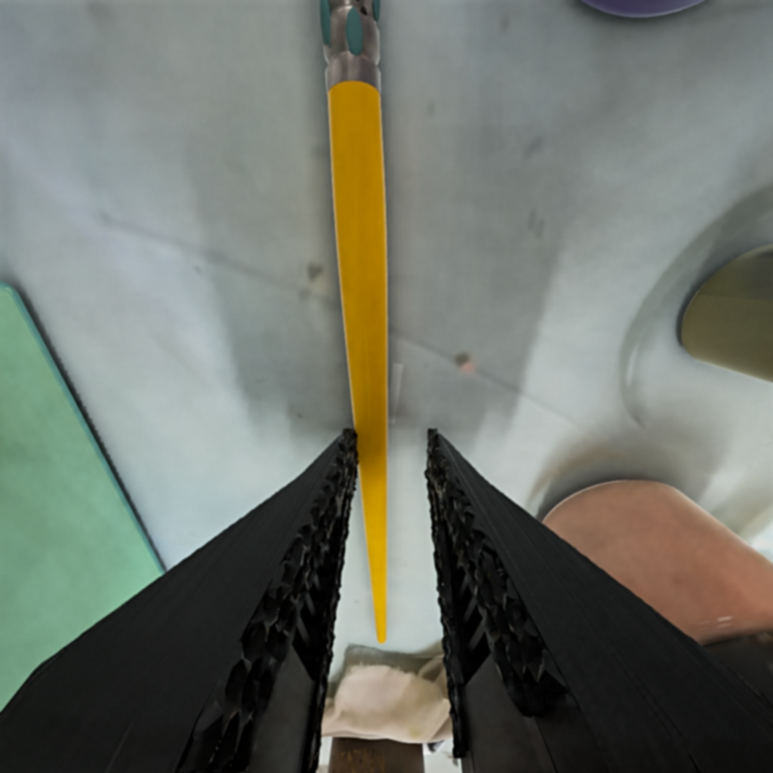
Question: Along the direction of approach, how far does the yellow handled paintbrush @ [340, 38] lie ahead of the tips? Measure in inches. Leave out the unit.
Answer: 0.3

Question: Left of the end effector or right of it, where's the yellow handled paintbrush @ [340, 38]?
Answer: left

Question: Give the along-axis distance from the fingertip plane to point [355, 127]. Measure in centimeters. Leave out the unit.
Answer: 0.6

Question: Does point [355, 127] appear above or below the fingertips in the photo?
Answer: above

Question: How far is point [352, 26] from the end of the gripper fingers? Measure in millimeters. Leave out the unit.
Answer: 104

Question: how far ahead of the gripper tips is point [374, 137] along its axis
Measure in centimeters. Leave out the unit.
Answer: 0.8

